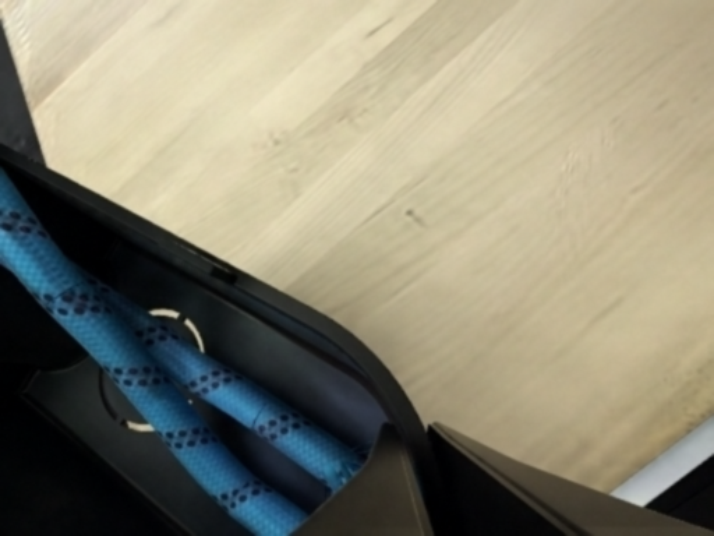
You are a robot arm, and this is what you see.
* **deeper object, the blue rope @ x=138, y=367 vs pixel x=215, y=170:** Pixel x=215, y=170.
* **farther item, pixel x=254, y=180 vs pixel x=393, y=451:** Pixel x=254, y=180.
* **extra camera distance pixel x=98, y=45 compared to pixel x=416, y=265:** 18 centimeters.
